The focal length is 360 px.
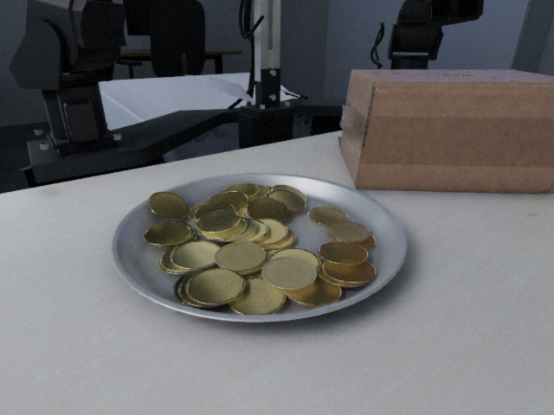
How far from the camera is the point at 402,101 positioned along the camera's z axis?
322 millimetres

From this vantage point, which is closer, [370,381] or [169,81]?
[370,381]

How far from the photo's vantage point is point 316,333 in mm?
190

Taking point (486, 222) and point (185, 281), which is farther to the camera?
point (486, 222)

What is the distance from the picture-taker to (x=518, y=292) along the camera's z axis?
8.72 inches

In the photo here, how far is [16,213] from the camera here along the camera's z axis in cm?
31.0

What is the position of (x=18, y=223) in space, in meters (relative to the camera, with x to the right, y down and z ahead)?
(-0.210, 0.013, 0.294)

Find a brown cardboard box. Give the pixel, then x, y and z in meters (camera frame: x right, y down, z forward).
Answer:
(385, 108), at (0.098, -0.089, 0.325)

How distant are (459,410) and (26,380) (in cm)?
18.9

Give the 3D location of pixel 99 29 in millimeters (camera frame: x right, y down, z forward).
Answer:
(-173, -174, 354)

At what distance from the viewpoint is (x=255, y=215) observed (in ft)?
0.951

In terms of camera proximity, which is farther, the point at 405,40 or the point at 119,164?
the point at 405,40

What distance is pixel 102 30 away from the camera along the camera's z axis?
357 millimetres

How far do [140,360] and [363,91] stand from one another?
30.0 cm

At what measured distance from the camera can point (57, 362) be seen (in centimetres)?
17.1

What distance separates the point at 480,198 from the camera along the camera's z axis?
13.76 inches

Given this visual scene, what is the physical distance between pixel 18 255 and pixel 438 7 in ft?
1.693

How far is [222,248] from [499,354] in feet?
0.547

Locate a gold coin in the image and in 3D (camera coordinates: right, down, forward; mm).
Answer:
[351, 252], at (50, 31, 244)
